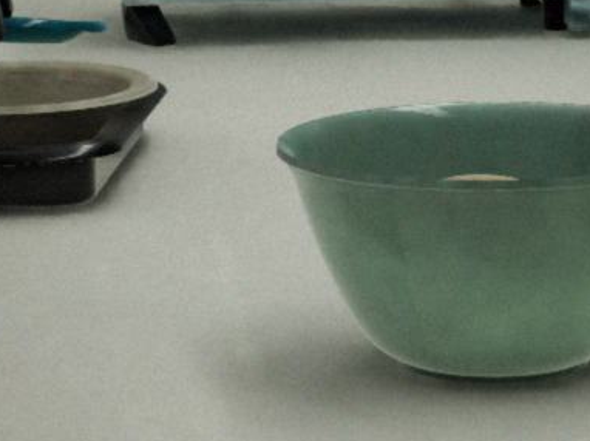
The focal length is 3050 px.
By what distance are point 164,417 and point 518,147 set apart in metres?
0.217

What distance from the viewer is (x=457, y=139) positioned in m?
1.259

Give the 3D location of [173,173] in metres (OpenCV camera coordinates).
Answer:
(-0.063, -0.024, 1.581)

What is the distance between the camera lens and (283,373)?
1.186 m

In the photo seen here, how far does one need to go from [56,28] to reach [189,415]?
0.483 metres

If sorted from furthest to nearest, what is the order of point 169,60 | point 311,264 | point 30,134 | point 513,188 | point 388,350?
1. point 169,60
2. point 30,134
3. point 311,264
4. point 388,350
5. point 513,188

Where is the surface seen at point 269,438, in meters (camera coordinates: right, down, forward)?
(-0.009, 0.079, 1.098)

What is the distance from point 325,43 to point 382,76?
13.7 cm

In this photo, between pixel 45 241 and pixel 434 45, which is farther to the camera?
pixel 434 45

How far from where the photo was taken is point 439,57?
1.939m

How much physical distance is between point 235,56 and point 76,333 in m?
0.721

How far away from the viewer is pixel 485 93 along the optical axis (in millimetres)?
1807

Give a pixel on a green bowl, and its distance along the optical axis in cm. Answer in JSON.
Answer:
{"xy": [411, 261], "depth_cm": 113.0}

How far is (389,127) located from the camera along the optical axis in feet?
4.104

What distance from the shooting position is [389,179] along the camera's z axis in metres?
1.113

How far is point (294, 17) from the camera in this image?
6.952 feet

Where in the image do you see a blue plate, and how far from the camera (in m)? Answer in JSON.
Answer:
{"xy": [50, 31], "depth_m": 1.584}

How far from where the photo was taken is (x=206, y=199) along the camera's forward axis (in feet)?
4.970

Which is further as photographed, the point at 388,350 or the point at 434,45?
the point at 434,45
